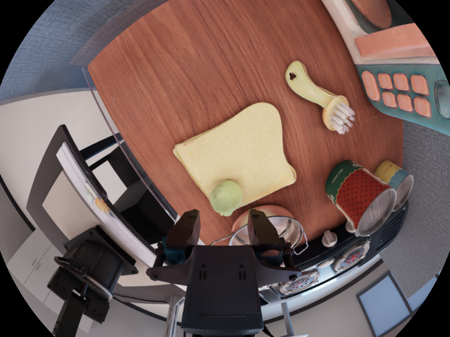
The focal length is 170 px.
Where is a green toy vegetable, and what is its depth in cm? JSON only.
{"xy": [230, 196], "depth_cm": 15.8}
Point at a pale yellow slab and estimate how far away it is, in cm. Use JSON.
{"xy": [231, 142], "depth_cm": 16.3}
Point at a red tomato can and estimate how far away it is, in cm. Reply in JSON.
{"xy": [358, 207], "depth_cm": 12.8}
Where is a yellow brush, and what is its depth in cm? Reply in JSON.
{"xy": [300, 86], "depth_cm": 13.8}
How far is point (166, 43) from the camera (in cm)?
12.8
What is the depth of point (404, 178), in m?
0.132
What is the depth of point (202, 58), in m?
0.137
